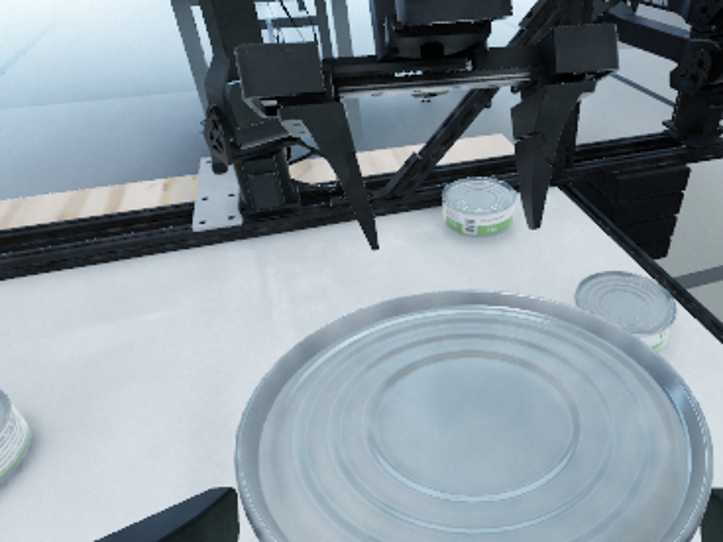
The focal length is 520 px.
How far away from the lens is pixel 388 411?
0.344ft

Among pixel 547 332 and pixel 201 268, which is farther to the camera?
pixel 201 268

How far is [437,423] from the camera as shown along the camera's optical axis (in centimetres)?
10.0

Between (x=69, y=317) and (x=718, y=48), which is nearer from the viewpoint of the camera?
(x=69, y=317)

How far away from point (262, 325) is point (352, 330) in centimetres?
38.5

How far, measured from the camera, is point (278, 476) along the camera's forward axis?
92 millimetres

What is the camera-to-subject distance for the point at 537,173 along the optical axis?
258mm

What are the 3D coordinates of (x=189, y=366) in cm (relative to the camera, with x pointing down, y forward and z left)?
(8.0, 47.4, 13.5)

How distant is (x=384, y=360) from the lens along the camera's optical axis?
11.9 cm

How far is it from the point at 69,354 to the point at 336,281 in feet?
0.756

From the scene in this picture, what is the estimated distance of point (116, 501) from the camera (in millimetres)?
381

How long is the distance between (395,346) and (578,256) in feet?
1.523

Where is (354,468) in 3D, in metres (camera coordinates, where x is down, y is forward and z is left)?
(0.034, 0.092, 0.000)

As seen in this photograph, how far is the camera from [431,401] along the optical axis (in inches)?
4.17

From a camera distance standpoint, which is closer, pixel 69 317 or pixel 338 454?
pixel 338 454

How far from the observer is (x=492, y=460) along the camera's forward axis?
9.0cm

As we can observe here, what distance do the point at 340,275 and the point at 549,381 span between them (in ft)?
1.470
